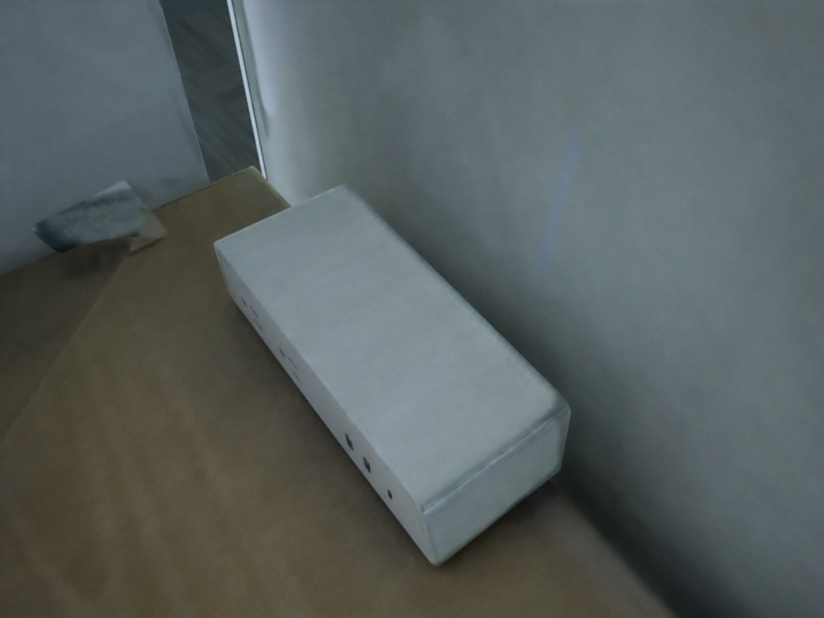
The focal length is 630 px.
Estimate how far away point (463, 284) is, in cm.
33.8
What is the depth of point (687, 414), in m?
0.245
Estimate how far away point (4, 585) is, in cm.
26.6
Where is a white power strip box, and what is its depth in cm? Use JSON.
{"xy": [418, 367], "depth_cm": 27.1}
